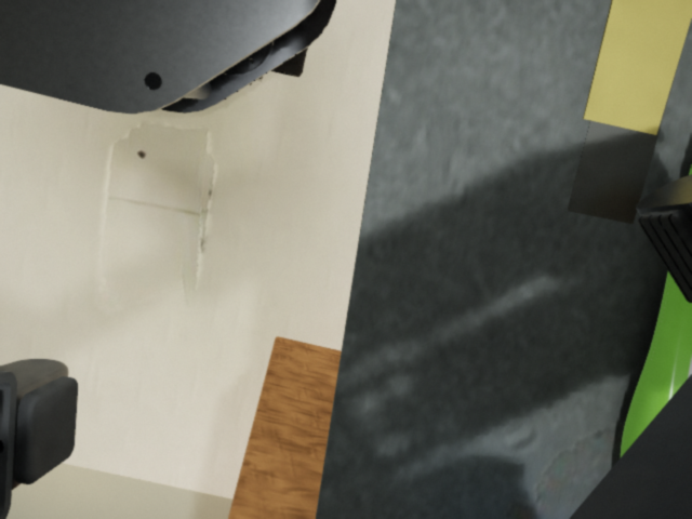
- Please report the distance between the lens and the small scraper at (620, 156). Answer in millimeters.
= 152
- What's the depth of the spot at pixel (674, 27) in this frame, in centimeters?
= 14.5
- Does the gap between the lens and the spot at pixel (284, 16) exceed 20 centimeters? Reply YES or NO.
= YES
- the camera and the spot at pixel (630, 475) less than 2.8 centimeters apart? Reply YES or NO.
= NO
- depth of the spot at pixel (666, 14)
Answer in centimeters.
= 14.5
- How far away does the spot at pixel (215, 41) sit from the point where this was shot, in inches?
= 18.6
